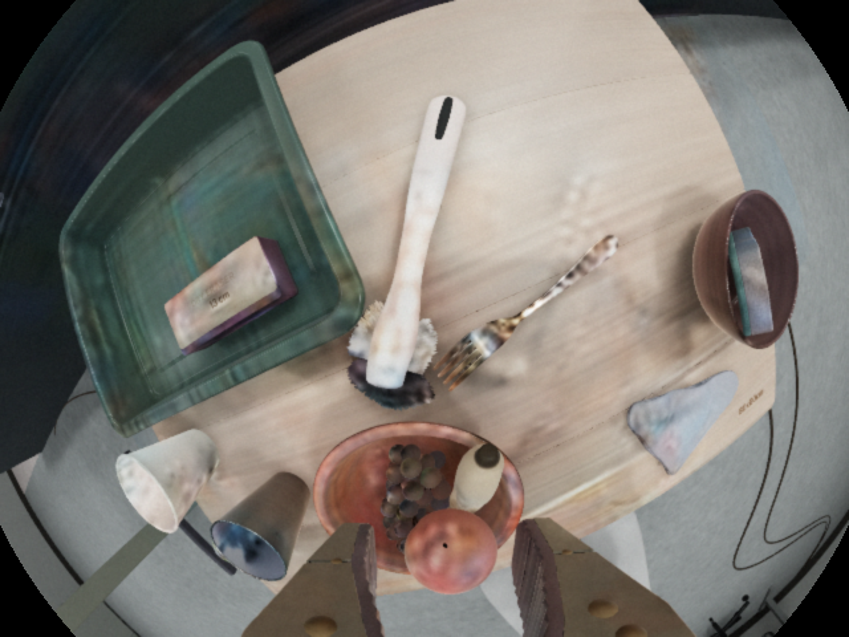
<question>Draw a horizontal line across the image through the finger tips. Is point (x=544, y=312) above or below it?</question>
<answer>Above</answer>
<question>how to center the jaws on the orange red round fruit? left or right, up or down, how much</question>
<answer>0.6 inches to the right, 2.9 inches down</answer>
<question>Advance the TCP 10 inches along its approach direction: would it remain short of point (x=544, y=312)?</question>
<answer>Nope</answer>
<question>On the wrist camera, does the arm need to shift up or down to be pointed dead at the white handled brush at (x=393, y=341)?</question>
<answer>Up</answer>
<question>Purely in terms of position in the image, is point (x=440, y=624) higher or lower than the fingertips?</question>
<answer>Lower</answer>
